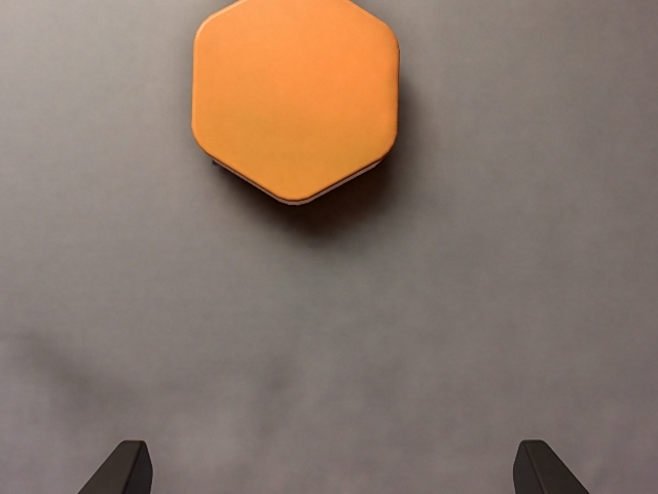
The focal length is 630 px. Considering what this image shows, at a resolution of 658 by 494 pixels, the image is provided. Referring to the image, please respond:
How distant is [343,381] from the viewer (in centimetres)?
16.0

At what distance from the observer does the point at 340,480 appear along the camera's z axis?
160 millimetres

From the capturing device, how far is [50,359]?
15.6 cm

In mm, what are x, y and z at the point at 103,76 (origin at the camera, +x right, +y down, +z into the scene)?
(-56, -42, 156)

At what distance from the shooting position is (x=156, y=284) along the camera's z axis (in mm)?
157

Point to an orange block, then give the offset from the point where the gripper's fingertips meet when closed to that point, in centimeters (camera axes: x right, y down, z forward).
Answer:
(331, 75), offset (0.0, -7.8, 2.6)

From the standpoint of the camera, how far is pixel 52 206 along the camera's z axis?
0.16m

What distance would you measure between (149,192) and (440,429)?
0.313 ft

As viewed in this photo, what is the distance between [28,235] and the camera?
0.16m

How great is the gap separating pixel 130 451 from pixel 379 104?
89mm

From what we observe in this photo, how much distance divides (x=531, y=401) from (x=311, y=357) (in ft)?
0.19

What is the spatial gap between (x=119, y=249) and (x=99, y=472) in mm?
66

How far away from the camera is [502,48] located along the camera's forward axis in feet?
0.53

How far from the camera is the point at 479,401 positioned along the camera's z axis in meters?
0.16

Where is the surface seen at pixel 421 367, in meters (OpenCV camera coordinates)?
(0.024, 0.031, 0.160)
